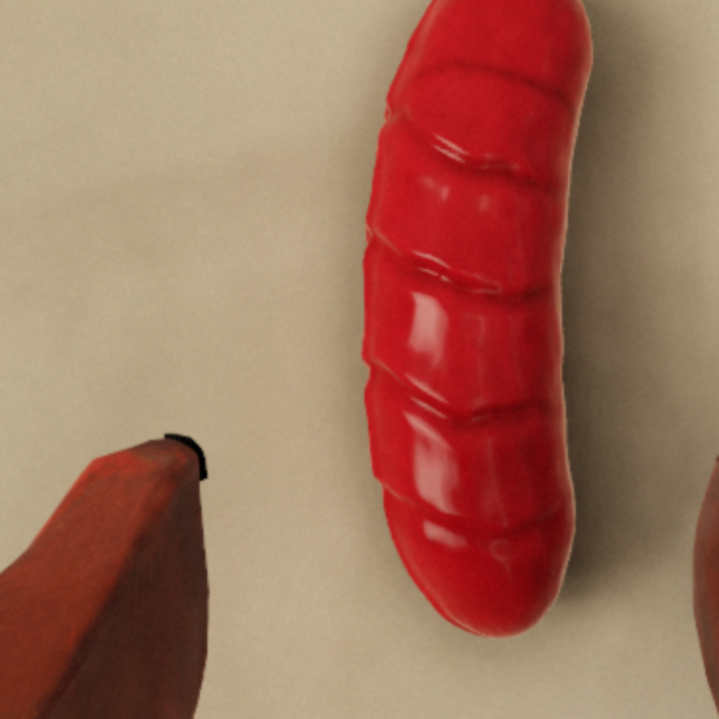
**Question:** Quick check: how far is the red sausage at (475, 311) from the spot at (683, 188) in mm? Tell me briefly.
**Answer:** About 49 mm.

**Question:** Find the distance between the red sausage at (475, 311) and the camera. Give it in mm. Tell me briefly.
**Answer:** Close to 162 mm.

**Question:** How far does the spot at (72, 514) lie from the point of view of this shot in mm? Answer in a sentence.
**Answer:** Its depth is about 106 mm.

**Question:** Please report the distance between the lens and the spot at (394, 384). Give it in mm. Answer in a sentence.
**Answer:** I'd say 167 mm.

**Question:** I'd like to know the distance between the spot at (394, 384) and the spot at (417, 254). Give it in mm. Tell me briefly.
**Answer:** Roughly 18 mm.

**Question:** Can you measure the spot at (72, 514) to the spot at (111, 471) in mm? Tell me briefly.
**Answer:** Roughly 8 mm.

